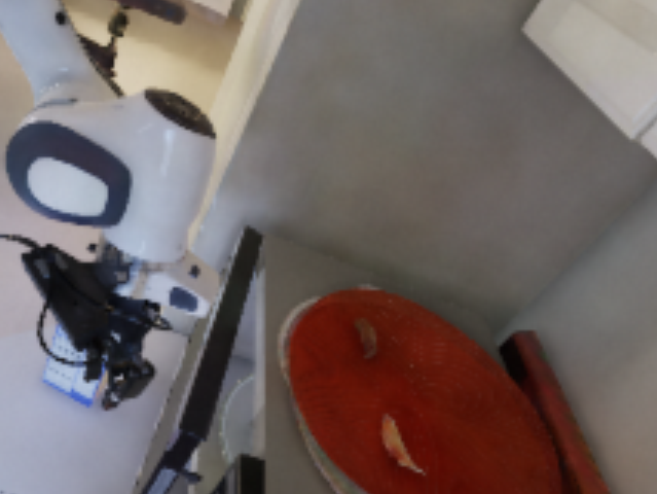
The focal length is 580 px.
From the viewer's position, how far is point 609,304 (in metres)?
0.989

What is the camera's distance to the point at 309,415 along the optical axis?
667 millimetres

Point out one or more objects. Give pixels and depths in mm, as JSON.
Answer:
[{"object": "round red disc", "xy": [436, 424], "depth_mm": 772}]

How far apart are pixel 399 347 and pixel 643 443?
0.317 meters

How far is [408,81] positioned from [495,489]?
1.826 feet

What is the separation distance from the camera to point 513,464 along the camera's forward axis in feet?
2.569

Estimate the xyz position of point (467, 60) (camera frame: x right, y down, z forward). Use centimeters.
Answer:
(16.2, -22.5, 92.2)

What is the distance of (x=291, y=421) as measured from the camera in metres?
0.657

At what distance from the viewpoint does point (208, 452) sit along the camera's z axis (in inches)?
33.85

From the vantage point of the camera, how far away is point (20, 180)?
1.559 ft

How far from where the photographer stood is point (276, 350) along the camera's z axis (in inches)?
29.41

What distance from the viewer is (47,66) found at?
0.556 m

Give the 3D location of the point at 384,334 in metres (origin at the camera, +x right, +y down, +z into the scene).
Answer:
(0.070, 0.138, 0.876)
